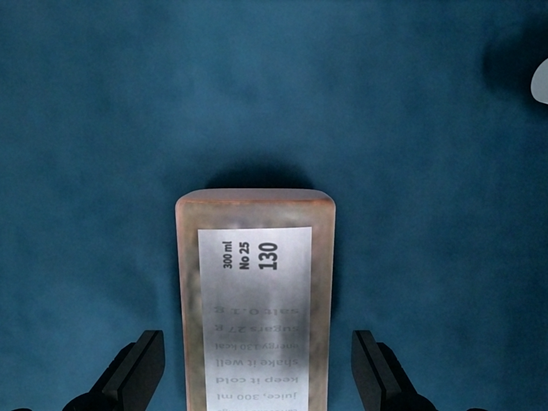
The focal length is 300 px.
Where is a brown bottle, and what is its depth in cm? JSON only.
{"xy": [264, 256], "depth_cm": 11.1}
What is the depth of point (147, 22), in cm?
13.4
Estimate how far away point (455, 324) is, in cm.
16.1
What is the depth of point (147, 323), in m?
0.160
